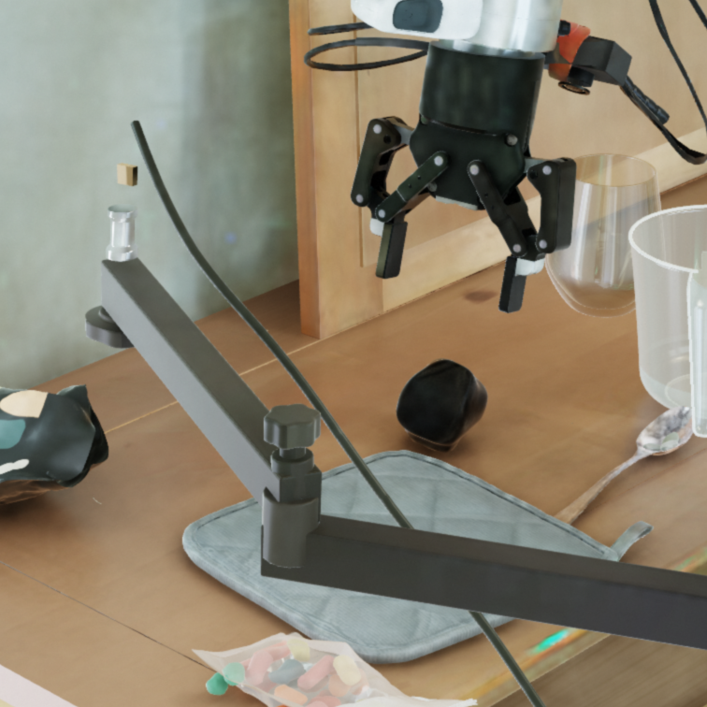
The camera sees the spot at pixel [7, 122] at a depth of 6.1 feet.
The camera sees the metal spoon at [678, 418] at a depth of 6.2 feet.
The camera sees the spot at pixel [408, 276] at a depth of 6.8 feet.
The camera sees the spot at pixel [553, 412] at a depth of 6.3 feet.
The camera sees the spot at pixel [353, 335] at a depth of 6.7 feet.
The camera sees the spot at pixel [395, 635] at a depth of 5.3 feet.
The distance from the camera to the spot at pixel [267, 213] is 6.8 feet.
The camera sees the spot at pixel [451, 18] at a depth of 5.6 feet.
